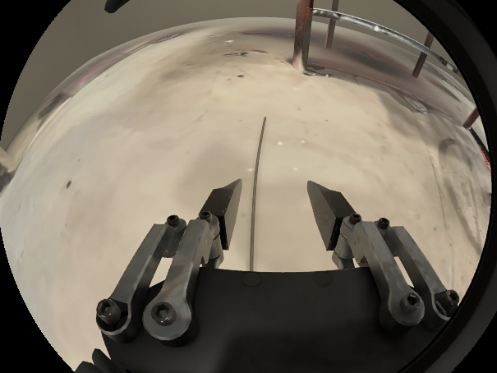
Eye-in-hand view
Does the direction the gripper faces take it within 1.3 inches of the surface at (256, 164)?
=> No
Tool tip moves 7.4 inches along its heading. Still short of the long thin rod at (251, 260) afterwards?
=> No
What's the lateral misalignment of the long thin rod at (251, 260) relative to the jaws? Reply in plain English.
=> Just about 1.1 inches to the left.
How far is the surface at (256, 164) in front of your fingers, counting only the direction they point? Reply in plain English.
=> 9.5 inches in the pointing direction.
